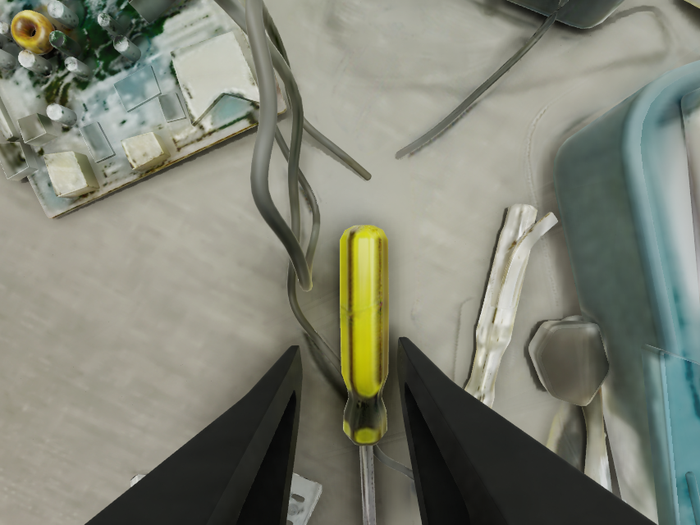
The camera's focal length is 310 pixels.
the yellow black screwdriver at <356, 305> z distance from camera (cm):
11.9
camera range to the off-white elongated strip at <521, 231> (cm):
12.6
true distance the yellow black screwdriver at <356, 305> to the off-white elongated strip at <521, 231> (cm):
7.3
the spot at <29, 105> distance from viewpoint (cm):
12.9
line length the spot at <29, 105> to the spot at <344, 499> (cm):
21.4
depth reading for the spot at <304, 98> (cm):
13.2
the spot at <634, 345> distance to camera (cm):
10.9
